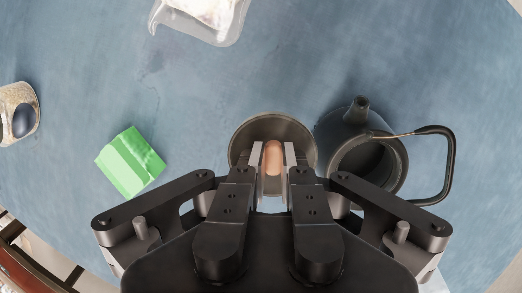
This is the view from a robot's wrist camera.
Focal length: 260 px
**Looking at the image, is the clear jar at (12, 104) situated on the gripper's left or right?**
Left

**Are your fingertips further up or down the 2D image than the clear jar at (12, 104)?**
Down

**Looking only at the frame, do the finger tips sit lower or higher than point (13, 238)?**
Higher

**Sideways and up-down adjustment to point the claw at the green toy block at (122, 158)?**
15.2 cm to the left, then 3.1 cm down

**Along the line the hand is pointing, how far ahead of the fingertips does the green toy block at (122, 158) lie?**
6.2 cm

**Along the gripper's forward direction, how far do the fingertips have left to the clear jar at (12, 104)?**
6.3 cm

